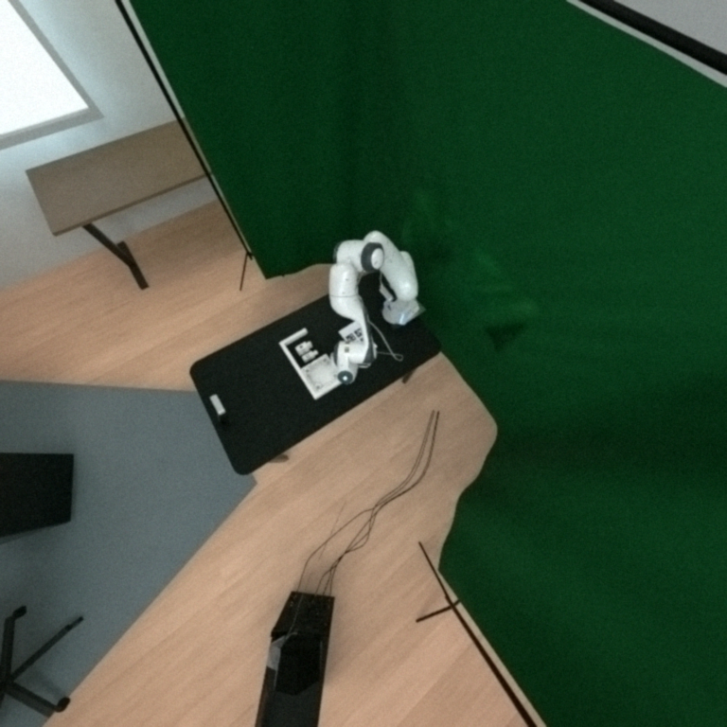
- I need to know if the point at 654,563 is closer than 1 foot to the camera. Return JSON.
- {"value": false}
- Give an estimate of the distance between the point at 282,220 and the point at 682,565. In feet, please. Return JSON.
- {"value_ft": 8.5}
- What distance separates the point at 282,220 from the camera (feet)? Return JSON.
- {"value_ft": 6.6}
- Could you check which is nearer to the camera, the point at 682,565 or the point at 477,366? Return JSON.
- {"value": "point at 682,565"}
